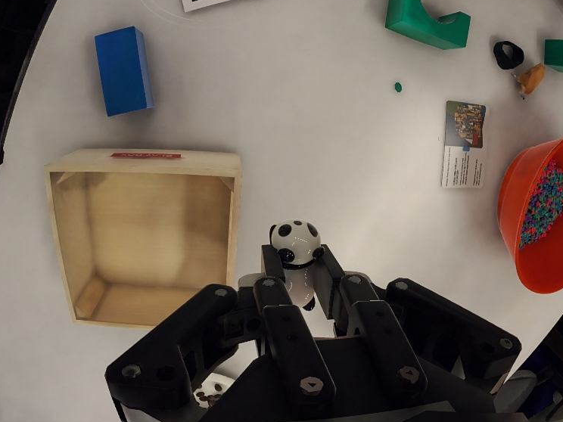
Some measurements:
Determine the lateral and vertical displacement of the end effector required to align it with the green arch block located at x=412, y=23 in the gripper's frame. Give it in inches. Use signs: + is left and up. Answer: [-3.9, +5.9]
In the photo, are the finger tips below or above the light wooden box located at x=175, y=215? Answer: Below.
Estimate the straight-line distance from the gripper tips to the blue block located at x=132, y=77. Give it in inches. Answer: 6.4
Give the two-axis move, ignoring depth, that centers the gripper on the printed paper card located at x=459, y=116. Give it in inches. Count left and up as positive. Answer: [-6.7, +3.3]
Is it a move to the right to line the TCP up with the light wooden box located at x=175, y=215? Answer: No.
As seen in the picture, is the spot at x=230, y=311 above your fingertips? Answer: No.
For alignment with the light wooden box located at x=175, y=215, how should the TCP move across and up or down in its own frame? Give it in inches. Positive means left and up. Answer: [+3.1, -0.4]
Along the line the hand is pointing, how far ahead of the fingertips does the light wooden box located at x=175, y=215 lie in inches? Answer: 4.4
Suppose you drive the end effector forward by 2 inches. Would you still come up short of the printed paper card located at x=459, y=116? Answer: Yes.
